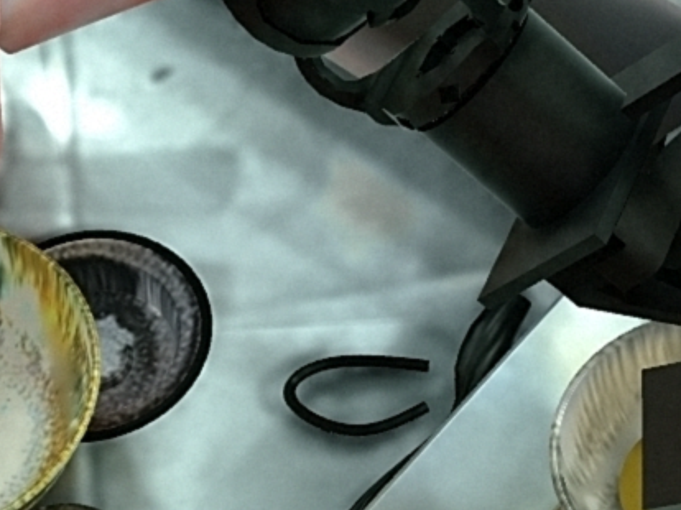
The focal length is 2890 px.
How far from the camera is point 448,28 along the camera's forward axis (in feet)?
3.288

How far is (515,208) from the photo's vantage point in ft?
3.269

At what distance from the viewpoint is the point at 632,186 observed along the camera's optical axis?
97.1cm

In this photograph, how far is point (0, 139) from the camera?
1423mm

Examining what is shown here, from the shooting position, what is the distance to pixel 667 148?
3.261 ft

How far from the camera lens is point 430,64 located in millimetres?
1000

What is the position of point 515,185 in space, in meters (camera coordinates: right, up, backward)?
(0.060, 0.024, -0.985)

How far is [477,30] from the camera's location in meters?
0.970

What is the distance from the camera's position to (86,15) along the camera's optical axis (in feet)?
4.383

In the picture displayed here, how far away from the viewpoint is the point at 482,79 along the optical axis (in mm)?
972
